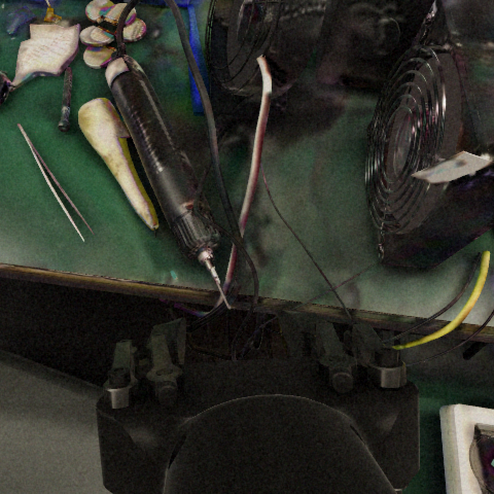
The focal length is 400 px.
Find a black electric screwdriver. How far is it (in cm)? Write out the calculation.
Pixel: (160, 156)
Edges: (151, 186), (193, 168)
Size in pixels = sqrt((193 - 151)^2 + (186 - 168)^2) = 46 px
Actual size: about 3.5 cm
Distance = focal length * actual size / size in pixels = 400 * 3.5 / 46 = 30.4 cm
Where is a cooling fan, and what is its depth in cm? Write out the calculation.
Pixel: (452, 153)
Edges: (412, 43), (482, 234)
Size in pixels = sqrt((482 - 412)^2 + (234 - 43)^2) = 203 px
Actual size: about 12.5 cm
Distance = focal length * actual size / size in pixels = 400 * 12.5 / 203 = 24.6 cm
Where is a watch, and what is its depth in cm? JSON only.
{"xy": [490, 450], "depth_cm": 32.0}
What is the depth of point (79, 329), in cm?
104.4
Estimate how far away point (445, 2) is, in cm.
22.8
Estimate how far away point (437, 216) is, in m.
0.226
